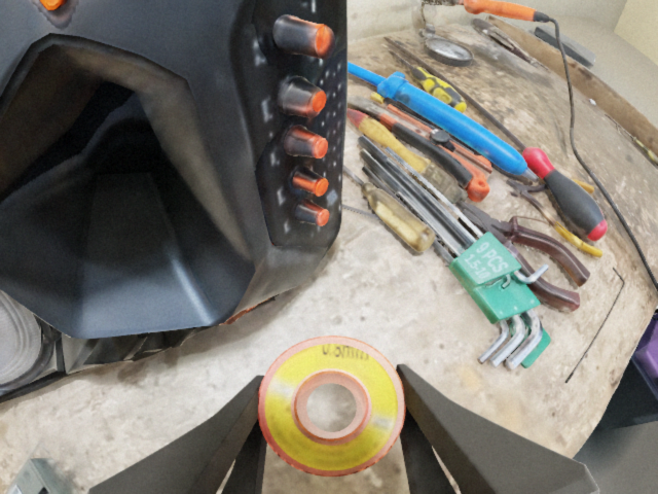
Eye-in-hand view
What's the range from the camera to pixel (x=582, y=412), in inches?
6.8 inches
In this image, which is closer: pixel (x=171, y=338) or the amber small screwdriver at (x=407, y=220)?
Pixel (x=171, y=338)
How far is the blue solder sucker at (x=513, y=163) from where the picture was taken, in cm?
26.4 centimeters
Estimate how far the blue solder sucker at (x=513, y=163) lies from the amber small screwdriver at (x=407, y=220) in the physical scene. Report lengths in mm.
136 millimeters
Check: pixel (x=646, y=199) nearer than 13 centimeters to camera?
No
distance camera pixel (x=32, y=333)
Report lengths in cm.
12.9 centimeters
